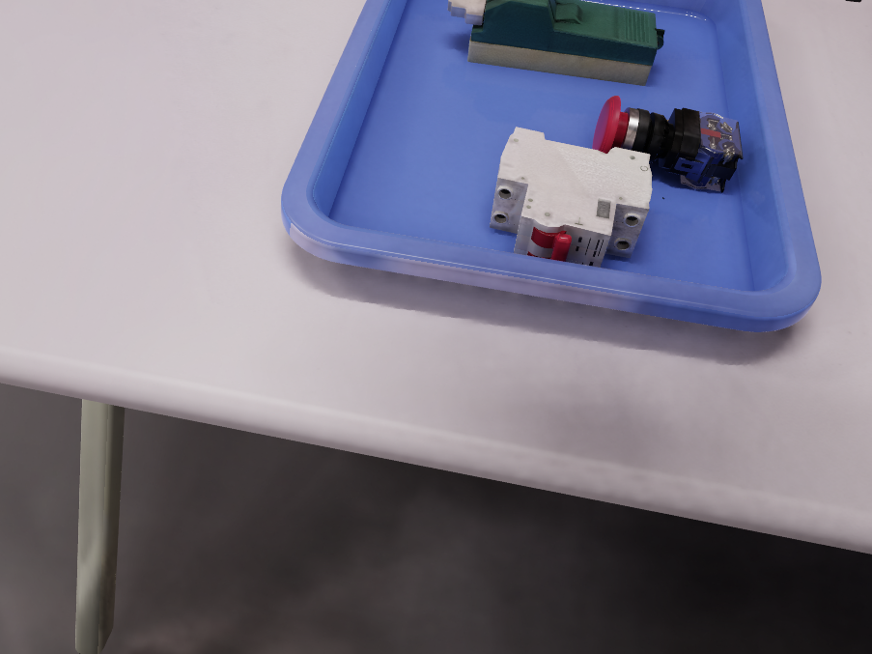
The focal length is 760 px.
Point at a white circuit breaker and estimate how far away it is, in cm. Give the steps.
Pixel: (571, 193)
Edge pixels: (496, 186), (645, 216)
Size in the image = √((645 − 496)² + (216 − 186)²) = 152 px
Real size ≈ 7.5 cm
Depth = focal length × real size / size in the image = 760 × 7.5 / 152 = 37.5 cm
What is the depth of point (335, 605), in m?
0.987
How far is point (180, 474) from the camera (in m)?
1.093
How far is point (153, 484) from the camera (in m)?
1.082
